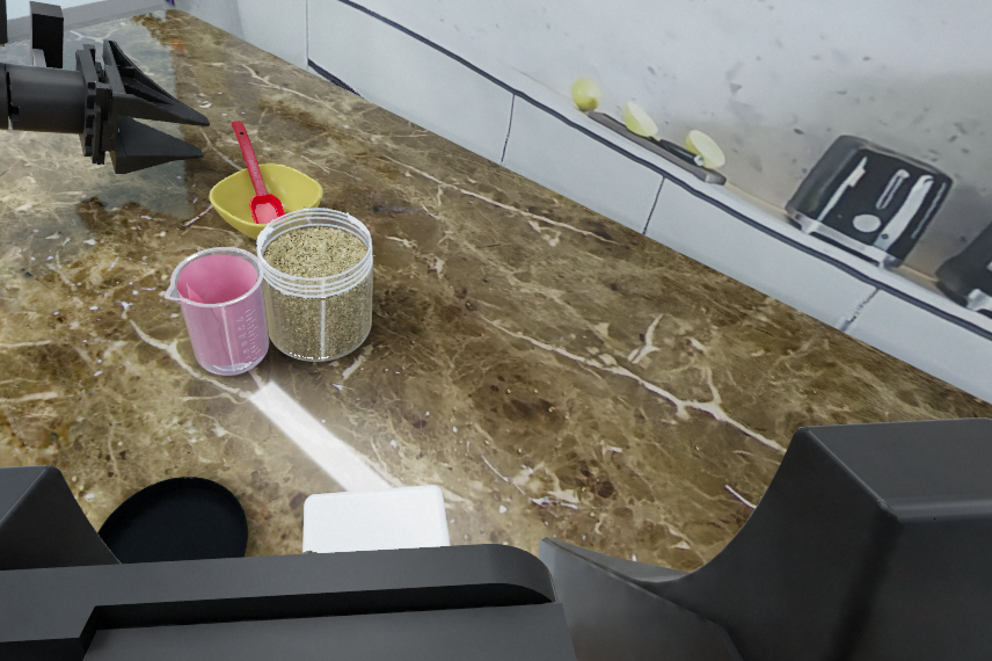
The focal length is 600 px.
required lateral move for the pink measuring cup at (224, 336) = left
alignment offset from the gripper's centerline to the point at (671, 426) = right: 192 mm and down: 162 mm
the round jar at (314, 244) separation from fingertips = 343 mm
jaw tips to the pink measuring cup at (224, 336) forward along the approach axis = 260 mm
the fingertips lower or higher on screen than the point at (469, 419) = lower
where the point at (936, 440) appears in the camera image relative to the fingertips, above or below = above
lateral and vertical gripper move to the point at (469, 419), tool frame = right: 40 mm and down: 151 mm
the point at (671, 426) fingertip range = 353 mm
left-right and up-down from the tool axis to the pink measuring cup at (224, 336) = left: 132 mm and down: 84 mm
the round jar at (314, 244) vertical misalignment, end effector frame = down: 44 mm
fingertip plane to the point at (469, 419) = 249 mm
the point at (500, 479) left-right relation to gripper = right
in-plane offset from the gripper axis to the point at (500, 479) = right: 56 mm and down: 167 mm
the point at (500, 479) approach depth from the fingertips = 204 mm
